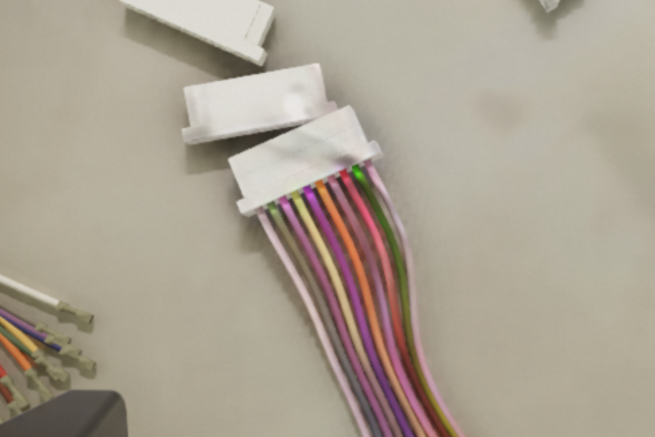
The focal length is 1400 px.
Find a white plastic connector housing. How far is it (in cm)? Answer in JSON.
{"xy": [224, 15], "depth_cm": 21.5}
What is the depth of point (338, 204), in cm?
21.9
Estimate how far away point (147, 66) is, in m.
0.219
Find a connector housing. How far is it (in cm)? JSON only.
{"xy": [243, 113], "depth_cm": 21.4}
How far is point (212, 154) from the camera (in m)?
0.219
